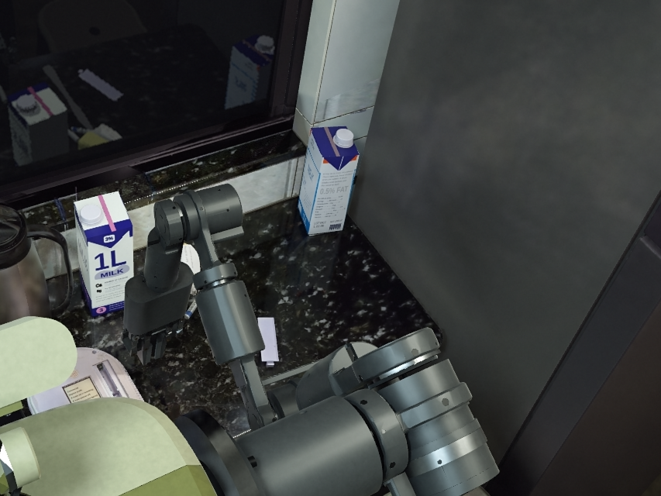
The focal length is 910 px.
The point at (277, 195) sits 1.8 m from the camera.
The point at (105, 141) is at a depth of 1.5 m.
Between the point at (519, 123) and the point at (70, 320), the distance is 0.8 m.
